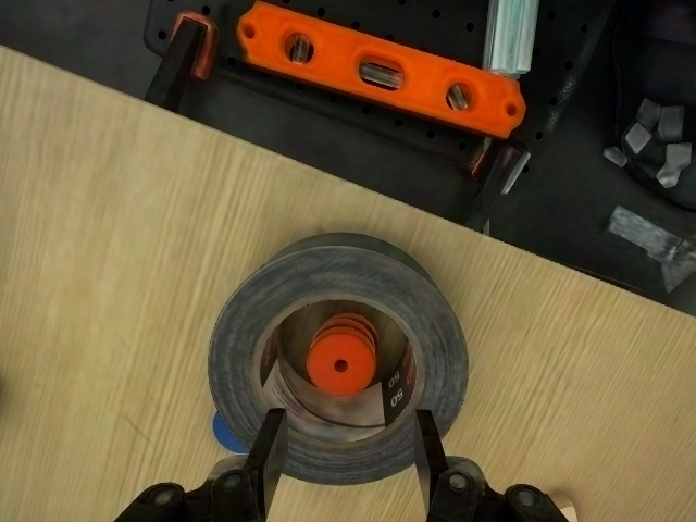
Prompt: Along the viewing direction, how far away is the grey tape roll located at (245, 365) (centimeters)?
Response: Somewhere near 18.3 cm.

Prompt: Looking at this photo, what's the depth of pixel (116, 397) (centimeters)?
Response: It's 24.3 cm away.

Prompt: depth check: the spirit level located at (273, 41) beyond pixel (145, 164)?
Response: Yes.

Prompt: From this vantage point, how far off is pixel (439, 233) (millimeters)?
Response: Around 214 mm.

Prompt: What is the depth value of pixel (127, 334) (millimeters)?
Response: The depth is 234 mm.

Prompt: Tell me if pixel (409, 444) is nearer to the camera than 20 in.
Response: Yes.

